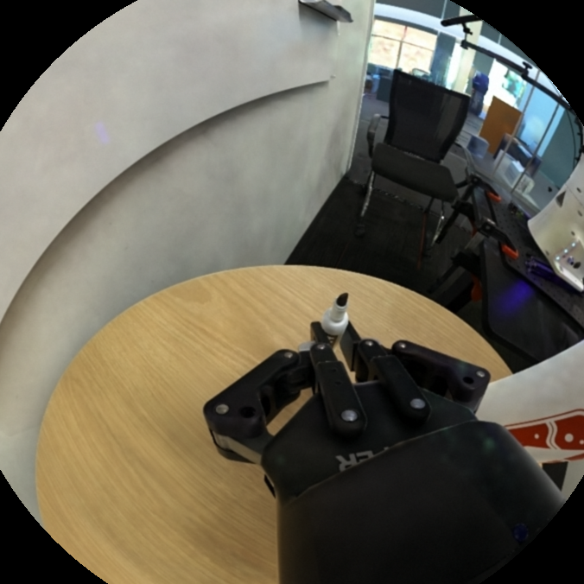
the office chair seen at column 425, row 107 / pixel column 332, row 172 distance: 72 cm
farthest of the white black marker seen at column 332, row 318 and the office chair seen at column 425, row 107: the office chair
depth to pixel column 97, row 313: 28 cm
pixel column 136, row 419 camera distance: 19 cm
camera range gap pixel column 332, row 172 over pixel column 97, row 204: 107 cm
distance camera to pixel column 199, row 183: 39 cm
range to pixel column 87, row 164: 16 cm
